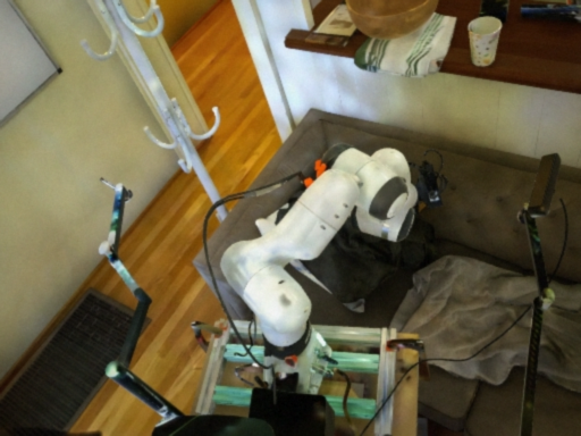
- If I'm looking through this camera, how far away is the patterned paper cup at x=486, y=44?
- Roughly 1.41 m
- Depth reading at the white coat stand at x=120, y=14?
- Roughly 1.38 m
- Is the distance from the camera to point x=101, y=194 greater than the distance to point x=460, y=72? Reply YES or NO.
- YES
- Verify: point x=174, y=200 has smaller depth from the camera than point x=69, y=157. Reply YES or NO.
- NO
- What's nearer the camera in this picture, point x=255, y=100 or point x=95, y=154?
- Point x=95, y=154
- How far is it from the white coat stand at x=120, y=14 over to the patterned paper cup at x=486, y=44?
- Roughly 0.99 m
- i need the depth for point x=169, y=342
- Roughly 2.42 m
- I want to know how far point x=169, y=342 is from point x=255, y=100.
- Roughly 1.67 m
